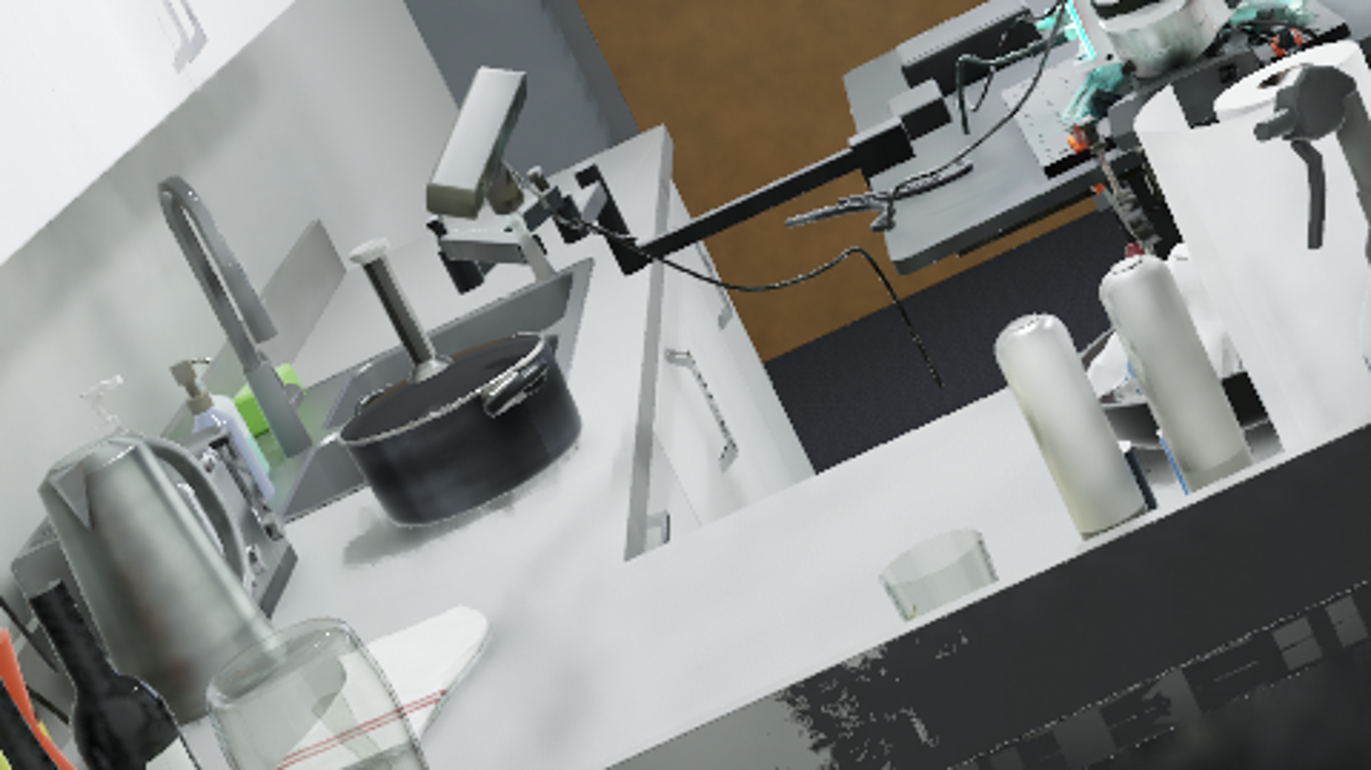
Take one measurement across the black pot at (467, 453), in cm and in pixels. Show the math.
Physical size ≈ 23.6 cm
Edges: (376, 497), (572, 392)
Size in the image = √((572 - 376)² + (497 - 392)²) = 222 px
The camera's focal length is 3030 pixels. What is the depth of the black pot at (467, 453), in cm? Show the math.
Depth = focal length · physical size / size in the image = 3030 · 23.6 / 222 = 322.1 cm
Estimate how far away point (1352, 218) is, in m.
2.02
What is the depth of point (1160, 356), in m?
2.01
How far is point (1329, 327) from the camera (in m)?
2.04
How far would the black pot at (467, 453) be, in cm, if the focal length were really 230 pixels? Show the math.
Depth = focal length · physical size / size in the image = 230 · 23.6 / 222 = 24.5 cm
